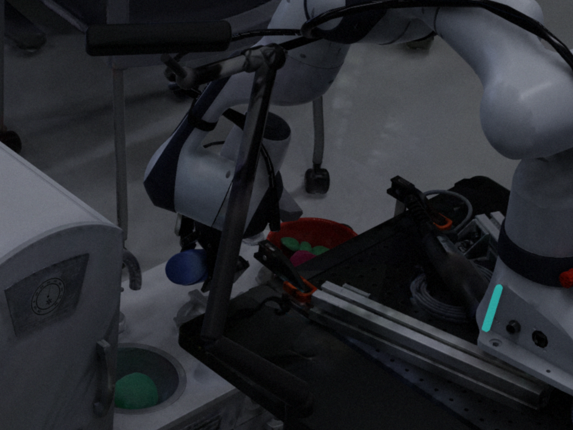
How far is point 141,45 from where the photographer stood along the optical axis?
98.78 inches

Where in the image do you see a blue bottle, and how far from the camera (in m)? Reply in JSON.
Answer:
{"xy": [194, 261], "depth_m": 3.127}

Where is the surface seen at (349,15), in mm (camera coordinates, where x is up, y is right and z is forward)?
(246, 78, 2605)

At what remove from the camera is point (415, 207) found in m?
2.910

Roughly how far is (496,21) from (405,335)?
430 mm

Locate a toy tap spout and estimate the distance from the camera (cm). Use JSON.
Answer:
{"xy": [129, 263], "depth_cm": 312.1}

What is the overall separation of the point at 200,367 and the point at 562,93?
3.085ft

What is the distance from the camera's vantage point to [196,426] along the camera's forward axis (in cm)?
310.4

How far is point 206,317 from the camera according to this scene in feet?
8.278

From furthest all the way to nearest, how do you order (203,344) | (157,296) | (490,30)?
(157,296) → (203,344) → (490,30)

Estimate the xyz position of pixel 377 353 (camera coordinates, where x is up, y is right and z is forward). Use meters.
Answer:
(-0.177, 0.117, 2.704)

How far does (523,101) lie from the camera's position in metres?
2.399

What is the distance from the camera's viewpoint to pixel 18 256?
8.673 feet

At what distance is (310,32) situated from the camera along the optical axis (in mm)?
2634

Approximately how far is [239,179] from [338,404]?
1.023ft

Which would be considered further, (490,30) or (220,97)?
(220,97)

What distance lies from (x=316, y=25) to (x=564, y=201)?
14.70 inches

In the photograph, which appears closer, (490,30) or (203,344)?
(490,30)

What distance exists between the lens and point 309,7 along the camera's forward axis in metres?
2.643
